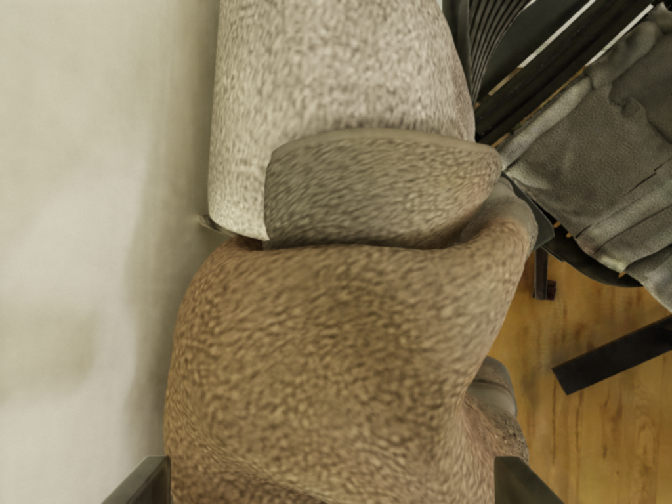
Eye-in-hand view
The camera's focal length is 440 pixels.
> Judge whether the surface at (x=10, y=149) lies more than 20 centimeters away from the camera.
No.
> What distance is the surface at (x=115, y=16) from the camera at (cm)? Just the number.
14.6
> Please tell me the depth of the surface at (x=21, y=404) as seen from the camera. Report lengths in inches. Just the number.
4.8
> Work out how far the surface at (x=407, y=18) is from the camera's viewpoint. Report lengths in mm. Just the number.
142
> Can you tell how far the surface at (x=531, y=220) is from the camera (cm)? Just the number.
23.0
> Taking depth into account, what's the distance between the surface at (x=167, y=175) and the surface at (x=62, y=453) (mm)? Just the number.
105
